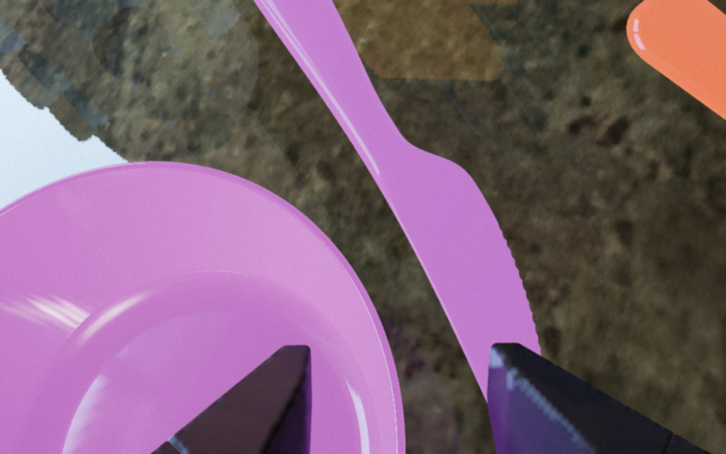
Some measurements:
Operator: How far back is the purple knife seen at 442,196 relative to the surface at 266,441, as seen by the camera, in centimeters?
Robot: Subtracting the depth of the surface at 266,441 from that of the purple knife seen at 442,196 gives 11.3 cm.
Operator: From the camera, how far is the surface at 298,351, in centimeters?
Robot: The surface at 298,351 has a depth from the camera of 10.4 cm.
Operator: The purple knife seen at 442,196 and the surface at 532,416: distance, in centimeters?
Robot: The Euclidean distance from the purple knife seen at 442,196 to the surface at 532,416 measures 10.5 cm.
